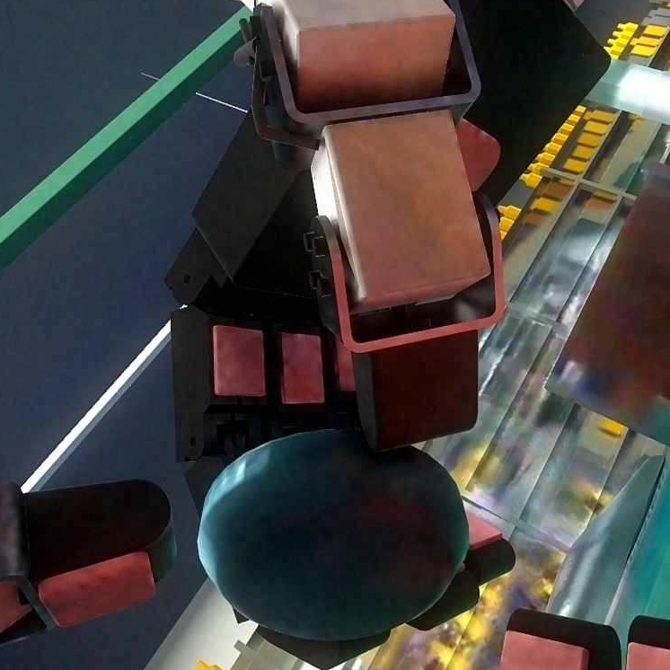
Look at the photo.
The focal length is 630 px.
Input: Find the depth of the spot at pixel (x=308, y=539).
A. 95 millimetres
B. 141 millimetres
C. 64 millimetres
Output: B. 141 millimetres
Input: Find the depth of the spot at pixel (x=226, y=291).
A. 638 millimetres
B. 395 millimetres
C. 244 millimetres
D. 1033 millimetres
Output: C. 244 millimetres
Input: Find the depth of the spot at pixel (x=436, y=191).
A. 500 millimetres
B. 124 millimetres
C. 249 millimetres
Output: B. 124 millimetres
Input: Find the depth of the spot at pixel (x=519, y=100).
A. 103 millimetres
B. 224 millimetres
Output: B. 224 millimetres
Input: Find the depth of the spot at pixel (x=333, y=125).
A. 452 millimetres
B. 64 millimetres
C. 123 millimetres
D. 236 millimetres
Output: C. 123 millimetres
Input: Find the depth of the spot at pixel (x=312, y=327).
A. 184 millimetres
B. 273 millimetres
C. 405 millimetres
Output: B. 273 millimetres
